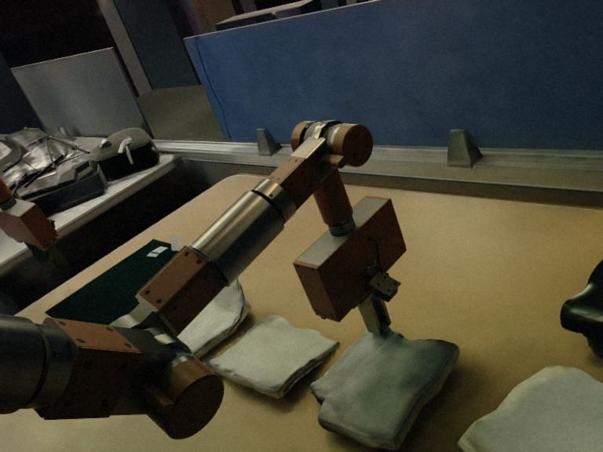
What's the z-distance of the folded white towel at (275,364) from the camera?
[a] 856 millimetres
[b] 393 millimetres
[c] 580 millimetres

[a] 856 millimetres

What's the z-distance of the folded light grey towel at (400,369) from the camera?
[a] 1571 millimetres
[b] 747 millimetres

[b] 747 millimetres

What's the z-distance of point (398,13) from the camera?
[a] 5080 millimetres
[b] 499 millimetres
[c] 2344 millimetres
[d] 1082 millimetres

[d] 1082 millimetres

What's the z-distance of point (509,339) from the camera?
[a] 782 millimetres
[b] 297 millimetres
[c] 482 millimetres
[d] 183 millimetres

[a] 782 millimetres

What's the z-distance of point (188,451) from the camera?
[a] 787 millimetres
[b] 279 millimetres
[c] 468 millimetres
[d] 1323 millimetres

[a] 787 millimetres

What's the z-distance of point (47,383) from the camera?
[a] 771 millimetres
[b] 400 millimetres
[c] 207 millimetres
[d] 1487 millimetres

[b] 400 millimetres

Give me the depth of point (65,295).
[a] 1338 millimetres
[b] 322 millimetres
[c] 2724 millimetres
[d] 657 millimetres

[a] 1338 millimetres

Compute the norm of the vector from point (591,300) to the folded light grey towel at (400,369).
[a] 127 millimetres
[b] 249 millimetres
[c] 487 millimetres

[b] 249 millimetres

